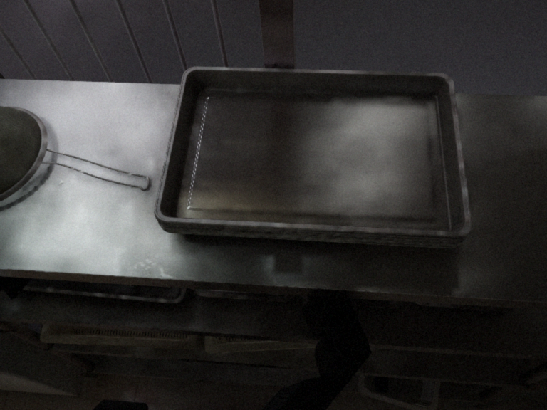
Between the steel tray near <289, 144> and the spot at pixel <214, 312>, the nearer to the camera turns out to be the steel tray near <289, 144>.
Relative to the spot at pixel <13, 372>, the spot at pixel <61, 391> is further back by 0.37 m.
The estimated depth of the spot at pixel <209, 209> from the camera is 0.98 m.
